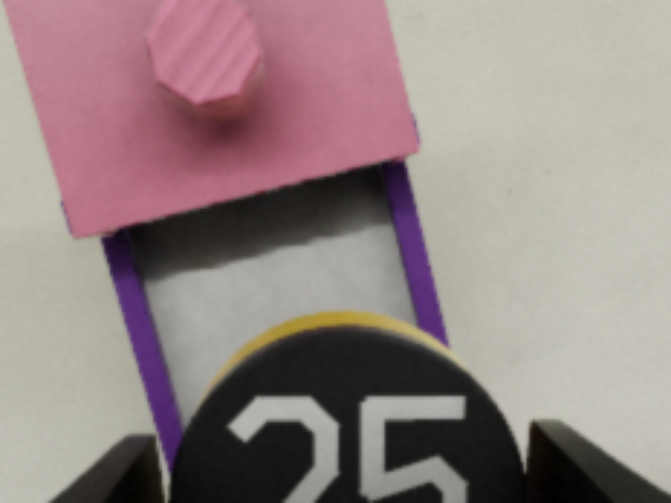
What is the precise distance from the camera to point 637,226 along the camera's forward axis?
0.27 metres

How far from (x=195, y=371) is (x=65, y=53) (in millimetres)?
67

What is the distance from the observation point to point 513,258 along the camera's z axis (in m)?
0.27

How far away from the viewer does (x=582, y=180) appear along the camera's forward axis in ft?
0.92

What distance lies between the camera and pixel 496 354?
0.26 metres

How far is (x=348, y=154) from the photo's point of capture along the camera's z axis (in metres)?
0.15

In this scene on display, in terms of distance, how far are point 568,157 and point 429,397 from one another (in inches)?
7.51

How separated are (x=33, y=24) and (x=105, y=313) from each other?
0.14m

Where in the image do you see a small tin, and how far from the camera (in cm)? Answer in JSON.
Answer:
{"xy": [354, 475], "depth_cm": 11.3}

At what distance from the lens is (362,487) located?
0.370 ft

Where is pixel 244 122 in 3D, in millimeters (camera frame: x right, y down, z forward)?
(-15, -21, 147)

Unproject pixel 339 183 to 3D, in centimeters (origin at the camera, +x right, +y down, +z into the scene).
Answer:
(0.1, -1.3, 17.6)

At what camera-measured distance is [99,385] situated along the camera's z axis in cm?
26.3

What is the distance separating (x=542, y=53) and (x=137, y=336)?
0.627 feet

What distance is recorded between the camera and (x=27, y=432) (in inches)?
10.19
